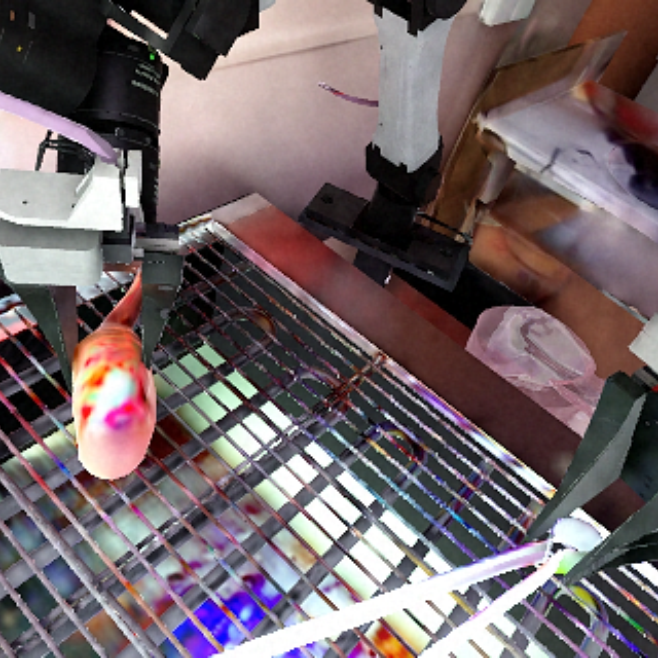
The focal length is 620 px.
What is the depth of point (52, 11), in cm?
29.2
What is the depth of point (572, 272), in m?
1.537
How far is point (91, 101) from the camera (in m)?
0.340
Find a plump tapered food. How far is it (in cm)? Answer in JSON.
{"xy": [116, 443], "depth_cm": 36.4}
